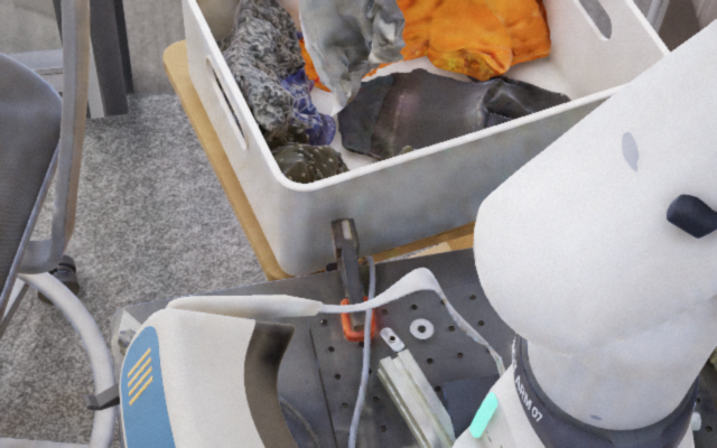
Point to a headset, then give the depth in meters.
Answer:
[230,374], 0.814 meters

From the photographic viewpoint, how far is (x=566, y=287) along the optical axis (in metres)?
0.62

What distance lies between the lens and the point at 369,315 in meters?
1.04

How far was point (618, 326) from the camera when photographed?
0.64m

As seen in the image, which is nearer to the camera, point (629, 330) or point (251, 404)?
point (629, 330)

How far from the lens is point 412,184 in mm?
1111

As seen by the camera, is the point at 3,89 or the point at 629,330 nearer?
the point at 629,330

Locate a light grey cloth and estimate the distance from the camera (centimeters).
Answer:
(350, 30), 100.5 centimeters

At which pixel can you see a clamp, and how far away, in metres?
[341,227], 1.065 metres

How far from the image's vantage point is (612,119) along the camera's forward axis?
621 millimetres

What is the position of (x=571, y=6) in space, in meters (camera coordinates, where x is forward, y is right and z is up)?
(1.276, 0.212, 0.216)

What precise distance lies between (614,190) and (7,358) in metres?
1.44

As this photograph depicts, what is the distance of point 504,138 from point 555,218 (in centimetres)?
49.7

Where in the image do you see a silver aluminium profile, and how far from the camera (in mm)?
(436, 421), 990 mm

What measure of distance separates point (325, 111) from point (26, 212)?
32.0 centimetres

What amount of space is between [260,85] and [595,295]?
1.863ft

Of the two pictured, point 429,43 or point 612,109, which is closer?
point 612,109

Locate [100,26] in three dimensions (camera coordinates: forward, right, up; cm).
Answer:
(195.7, -39.3, 30.1)

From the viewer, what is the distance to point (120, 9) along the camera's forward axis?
199.6cm

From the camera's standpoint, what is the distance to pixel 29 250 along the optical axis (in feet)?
3.87

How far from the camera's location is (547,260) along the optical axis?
2.043 feet
